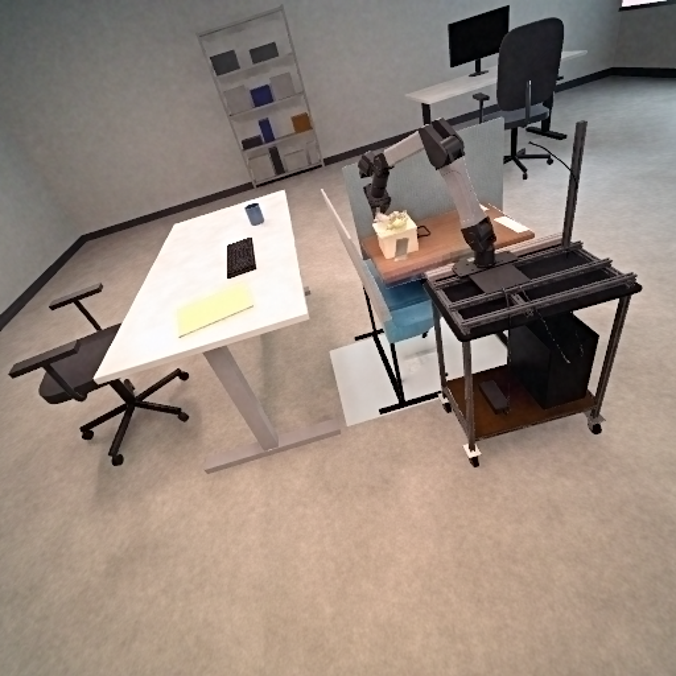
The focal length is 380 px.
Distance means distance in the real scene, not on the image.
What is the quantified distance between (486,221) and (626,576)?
111.9 cm

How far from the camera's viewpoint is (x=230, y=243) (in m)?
1.925

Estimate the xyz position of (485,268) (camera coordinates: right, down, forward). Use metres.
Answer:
(0.474, -0.223, 1.220)

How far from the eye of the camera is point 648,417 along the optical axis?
56.57 inches

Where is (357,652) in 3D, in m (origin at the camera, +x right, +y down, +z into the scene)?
(0.056, 0.926, 1.113)

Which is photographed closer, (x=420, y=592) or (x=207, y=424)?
(x=420, y=592)

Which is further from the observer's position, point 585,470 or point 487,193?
point 487,193

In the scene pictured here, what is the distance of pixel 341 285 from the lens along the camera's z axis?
9.050ft

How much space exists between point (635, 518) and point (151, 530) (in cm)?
179.3

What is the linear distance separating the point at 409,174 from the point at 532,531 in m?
1.410

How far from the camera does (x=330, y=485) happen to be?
1.551m

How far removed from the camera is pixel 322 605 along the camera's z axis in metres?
1.228

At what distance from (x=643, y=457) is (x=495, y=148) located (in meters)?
1.311

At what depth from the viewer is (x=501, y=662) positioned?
3.352ft

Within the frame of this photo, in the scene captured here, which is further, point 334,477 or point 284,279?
point 334,477

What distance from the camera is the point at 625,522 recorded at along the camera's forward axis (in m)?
1.197

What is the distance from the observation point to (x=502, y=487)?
4.504 feet
